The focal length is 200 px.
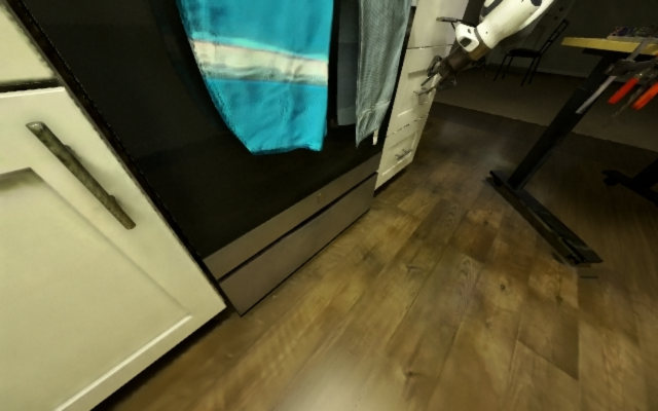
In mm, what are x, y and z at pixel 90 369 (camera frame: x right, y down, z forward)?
(-473, 326, 404)

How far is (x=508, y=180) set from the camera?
1.19 metres

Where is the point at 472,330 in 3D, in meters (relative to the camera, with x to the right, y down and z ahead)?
(0.484, 0.422, 0.685)

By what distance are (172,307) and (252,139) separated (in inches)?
17.59

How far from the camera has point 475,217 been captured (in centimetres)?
109.7

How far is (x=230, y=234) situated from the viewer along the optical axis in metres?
0.47

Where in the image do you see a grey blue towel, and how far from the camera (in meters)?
(365, 102), 0.469 meters

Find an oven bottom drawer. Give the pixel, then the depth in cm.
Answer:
[285, 258], 69.8 cm

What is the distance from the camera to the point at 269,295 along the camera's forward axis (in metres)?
0.75

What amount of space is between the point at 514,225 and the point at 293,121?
127.5cm

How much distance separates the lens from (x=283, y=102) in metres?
0.33

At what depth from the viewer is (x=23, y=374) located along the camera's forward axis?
0.33 metres

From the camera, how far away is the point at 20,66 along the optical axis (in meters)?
0.20

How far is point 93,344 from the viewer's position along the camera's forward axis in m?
0.38

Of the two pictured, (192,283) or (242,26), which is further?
(192,283)

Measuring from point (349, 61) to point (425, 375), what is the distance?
0.85m

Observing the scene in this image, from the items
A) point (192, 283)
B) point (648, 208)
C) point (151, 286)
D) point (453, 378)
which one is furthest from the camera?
point (648, 208)

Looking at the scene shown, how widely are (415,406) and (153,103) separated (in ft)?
2.83

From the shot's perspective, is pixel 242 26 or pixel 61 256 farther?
pixel 61 256
